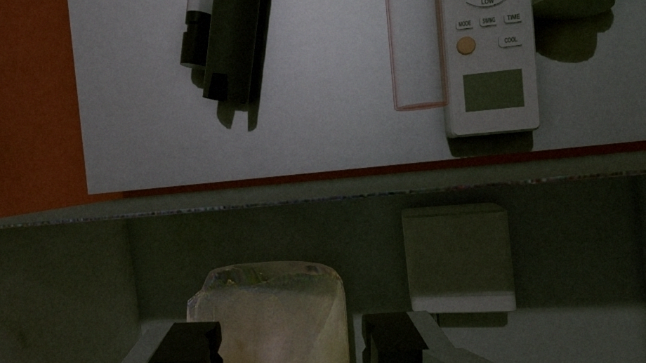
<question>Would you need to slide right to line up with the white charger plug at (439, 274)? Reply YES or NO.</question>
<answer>YES.</answer>
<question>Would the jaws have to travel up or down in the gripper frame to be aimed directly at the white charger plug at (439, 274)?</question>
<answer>Down.</answer>
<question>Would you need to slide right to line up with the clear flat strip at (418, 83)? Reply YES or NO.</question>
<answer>YES.</answer>
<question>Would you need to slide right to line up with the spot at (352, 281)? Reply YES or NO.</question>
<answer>YES.</answer>
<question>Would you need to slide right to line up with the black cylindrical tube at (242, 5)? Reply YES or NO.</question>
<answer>NO.</answer>
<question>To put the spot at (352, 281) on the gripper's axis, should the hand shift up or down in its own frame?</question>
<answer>Down.</answer>
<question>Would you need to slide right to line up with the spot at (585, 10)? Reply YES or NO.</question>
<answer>YES.</answer>
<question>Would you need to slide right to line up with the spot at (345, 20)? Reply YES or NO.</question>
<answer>YES.</answer>
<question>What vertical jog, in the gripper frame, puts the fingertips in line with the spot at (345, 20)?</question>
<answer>Up: 11.5 cm.</answer>
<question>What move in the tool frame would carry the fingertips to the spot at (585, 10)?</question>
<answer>Right: 14.3 cm, up: 11.0 cm, forward: 9.8 cm.</answer>
